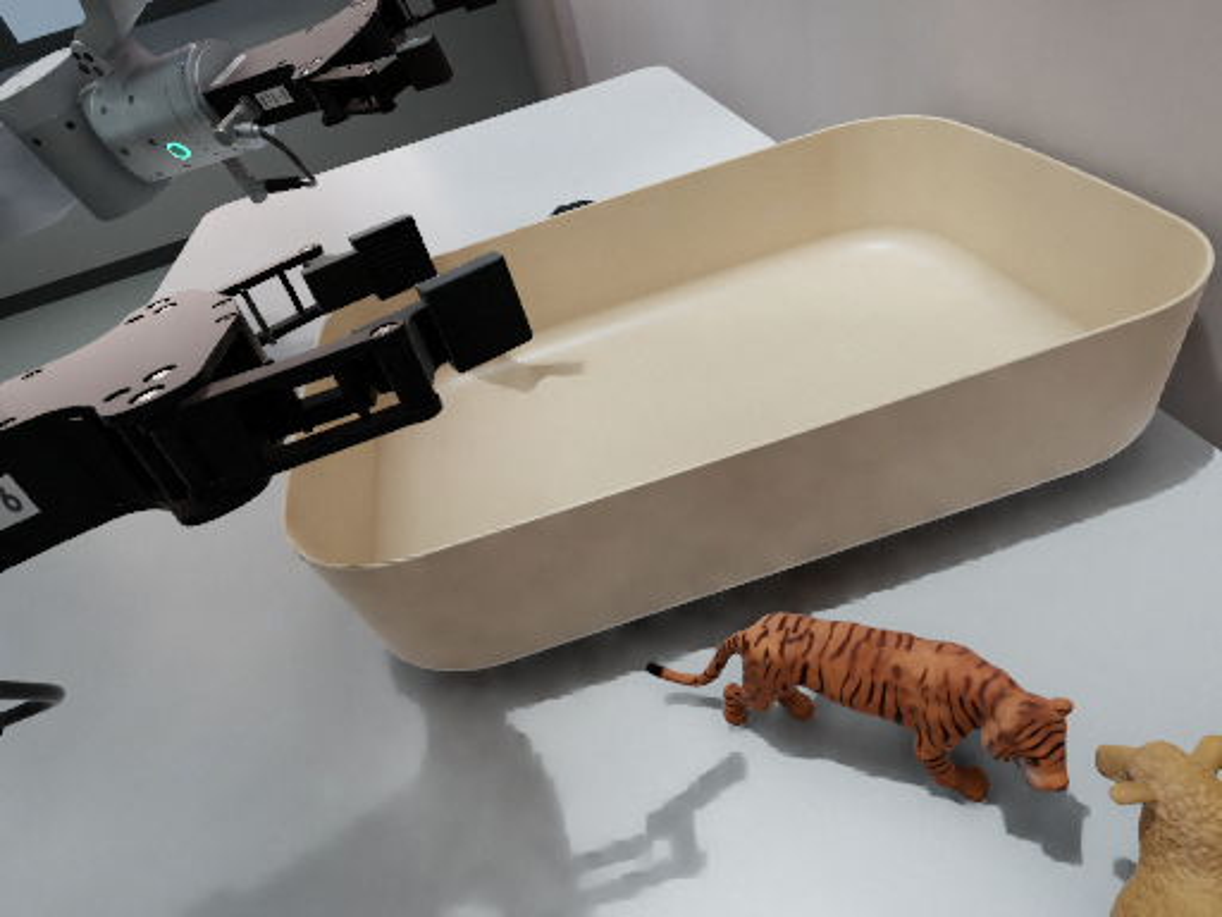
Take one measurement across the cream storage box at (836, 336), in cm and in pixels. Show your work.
Real size ~ 36.9 cm
Opposite edges: (281, 522), (1185, 220)
Size in pixels = sqrt((1185 - 281)**2 + (522 - 220)**2) = 953 px
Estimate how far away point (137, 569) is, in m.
0.414
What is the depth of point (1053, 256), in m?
0.356
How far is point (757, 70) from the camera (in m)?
0.676
